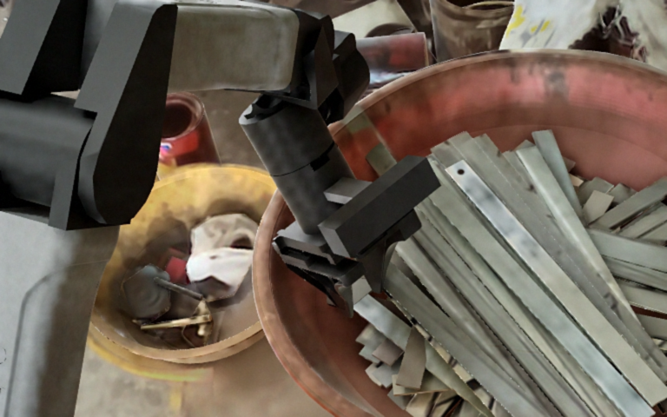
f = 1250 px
Input: How far away from the viewer does the metal strip at column 379, row 320 sit? Use mm. Just the number.
Output: 1064
Input: Find the depth of pixel column 536, row 22. Use mm. Just the number.
Output: 1851
Input: How far is pixel column 3, row 199 from me, looking through this camera? Use mm. Just the number.
Output: 690
Input: At what distance from the camera does pixel column 229, row 191 appear? Use mm. Just the number.
Output: 2053
Input: How distant is pixel column 49, row 397 from the metal strip at column 379, row 320? Use mm. Just the number.
Output: 415
Input: Which one is deeper in the image, pixel column 128, row 341 or pixel column 49, row 397?
Output: pixel column 128, row 341
Input: What's the distance from my viewpoint to pixel column 591, row 250? Use mm. Just the number.
Output: 1059
